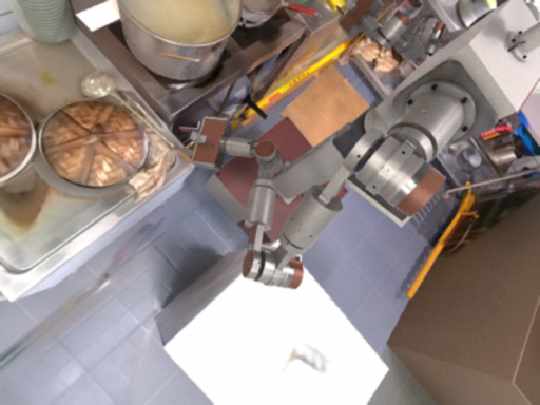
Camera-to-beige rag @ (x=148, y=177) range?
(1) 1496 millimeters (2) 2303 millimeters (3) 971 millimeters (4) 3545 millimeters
(3) 971 millimeters
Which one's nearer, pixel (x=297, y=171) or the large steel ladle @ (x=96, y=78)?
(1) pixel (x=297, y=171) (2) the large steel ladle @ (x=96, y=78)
(2) the large steel ladle @ (x=96, y=78)
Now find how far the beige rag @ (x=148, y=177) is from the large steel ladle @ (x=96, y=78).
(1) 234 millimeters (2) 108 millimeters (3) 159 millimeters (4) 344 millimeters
(4) 344 millimeters
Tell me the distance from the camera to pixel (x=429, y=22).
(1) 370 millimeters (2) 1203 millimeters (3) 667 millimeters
(2) 1203 millimeters
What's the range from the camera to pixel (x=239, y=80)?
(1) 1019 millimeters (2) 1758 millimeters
(2) 1758 millimeters
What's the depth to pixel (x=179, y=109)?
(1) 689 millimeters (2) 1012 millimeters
(2) 1012 millimeters
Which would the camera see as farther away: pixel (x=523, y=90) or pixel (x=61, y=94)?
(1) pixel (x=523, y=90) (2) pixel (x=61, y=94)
(2) pixel (x=61, y=94)
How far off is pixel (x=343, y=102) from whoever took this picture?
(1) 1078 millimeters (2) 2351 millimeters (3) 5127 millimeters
(2) 2351 millimeters
